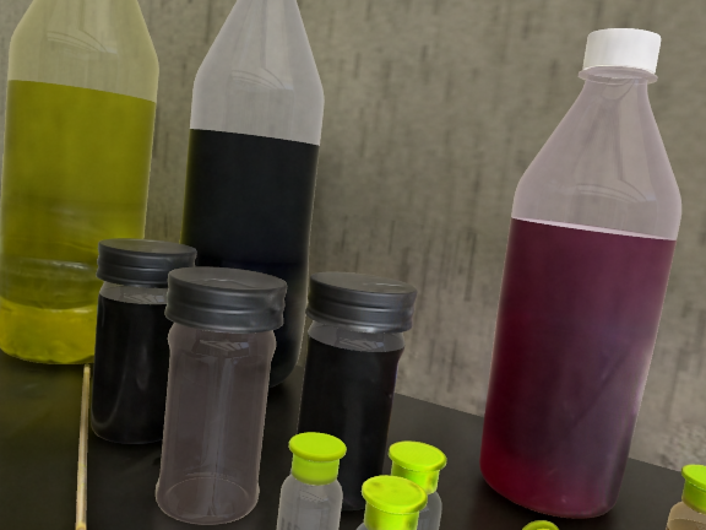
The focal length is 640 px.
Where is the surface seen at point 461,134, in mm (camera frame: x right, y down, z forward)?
(66, -80, 394)

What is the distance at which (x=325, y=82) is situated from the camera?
0.431m

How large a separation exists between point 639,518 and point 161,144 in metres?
0.403

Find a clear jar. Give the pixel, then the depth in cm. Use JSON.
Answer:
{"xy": [216, 387], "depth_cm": 22.9}

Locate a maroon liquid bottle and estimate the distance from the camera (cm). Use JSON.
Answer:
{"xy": [577, 243], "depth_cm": 25.9}

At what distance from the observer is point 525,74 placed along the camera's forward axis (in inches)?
14.79

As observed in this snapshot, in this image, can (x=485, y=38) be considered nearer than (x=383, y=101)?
Yes

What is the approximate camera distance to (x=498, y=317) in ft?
0.972

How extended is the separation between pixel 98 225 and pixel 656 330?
11.87 inches

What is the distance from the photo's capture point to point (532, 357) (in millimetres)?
273

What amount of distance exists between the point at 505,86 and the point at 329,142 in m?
0.121

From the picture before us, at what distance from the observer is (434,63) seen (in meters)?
0.398

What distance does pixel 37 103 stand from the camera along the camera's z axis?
35.8 cm

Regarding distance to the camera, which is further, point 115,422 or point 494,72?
point 494,72

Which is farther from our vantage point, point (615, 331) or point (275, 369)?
point (275, 369)

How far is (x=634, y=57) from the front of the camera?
0.265m

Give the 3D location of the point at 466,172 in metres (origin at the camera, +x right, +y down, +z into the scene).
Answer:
(0.069, -0.057, 0.395)

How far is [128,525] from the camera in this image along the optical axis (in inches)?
9.18

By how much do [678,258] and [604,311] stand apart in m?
0.118
